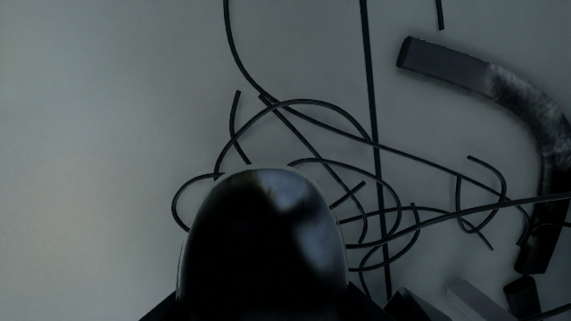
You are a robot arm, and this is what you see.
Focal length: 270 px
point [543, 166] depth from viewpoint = 18.0 cm
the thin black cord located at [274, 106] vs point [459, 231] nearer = the thin black cord located at [274, 106]
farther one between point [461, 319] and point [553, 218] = point [461, 319]
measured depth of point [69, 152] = 13.5 cm
